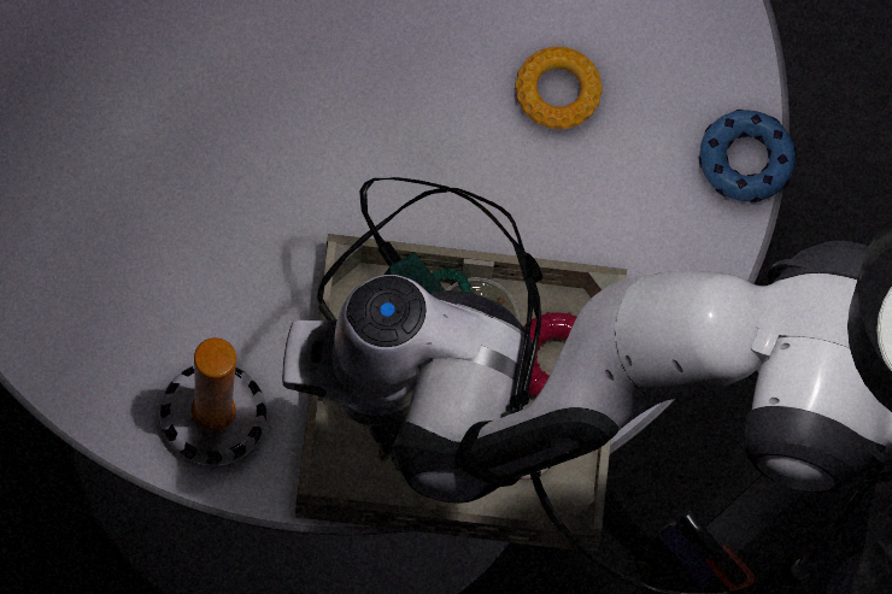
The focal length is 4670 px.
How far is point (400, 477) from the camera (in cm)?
461.6
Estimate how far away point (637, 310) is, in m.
3.969
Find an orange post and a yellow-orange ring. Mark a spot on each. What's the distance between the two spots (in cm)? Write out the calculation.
Orange post: at (201, 398), depth ≈ 452.5 cm
Yellow-orange ring: at (547, 119), depth ≈ 471.9 cm
Gap across the image ≈ 44.6 cm
Depth gap = 471.9 − 452.5 = 19.4 cm
Distance = √(gap across the image² + depth gap²) = √(44.6² + 19.4²) = 48.6 cm
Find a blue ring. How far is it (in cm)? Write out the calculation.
Location: (717, 177)
Edges: (705, 176), (789, 134)
Span in the image = √((789 − 705)² + (176 − 134)²) = 94 px
True span ≈ 9.6 cm
Depth = focal length × true span ÷ span in the image = 4670 × 9.6 ÷ 94 = 476.9 cm
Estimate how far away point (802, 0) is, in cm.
593.2
